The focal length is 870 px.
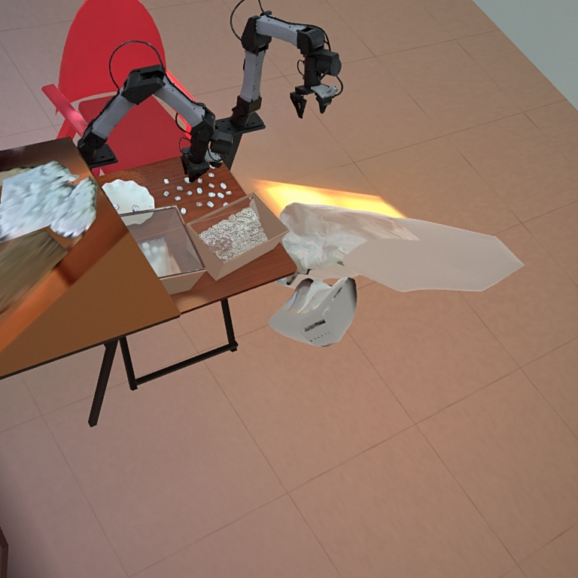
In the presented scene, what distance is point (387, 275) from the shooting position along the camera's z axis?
3162 mm

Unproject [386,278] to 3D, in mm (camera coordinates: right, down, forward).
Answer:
(352, -39, 3154)

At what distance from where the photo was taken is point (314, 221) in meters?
3.301

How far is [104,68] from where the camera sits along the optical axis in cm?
332.9

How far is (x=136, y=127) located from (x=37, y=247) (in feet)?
3.335

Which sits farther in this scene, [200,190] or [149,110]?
[149,110]

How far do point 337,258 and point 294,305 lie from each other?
0.887ft

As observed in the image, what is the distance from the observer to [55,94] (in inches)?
123.04

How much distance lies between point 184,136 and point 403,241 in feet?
3.051

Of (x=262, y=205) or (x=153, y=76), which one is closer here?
(x=153, y=76)

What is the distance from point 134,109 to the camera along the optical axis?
3.348 metres

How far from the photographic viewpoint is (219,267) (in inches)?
107.86

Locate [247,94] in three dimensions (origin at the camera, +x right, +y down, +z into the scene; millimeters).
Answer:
(-149, -694, 3115)

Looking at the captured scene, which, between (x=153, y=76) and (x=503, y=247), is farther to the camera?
(x=503, y=247)

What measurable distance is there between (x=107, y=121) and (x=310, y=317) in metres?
0.950

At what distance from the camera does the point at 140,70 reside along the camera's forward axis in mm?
2692

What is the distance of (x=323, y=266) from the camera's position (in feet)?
10.562

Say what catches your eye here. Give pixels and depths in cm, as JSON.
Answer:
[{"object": "translucent plastic bin", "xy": [213, 262], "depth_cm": 275.3}, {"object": "grey curved shell", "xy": [311, 323], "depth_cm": 304.5}]
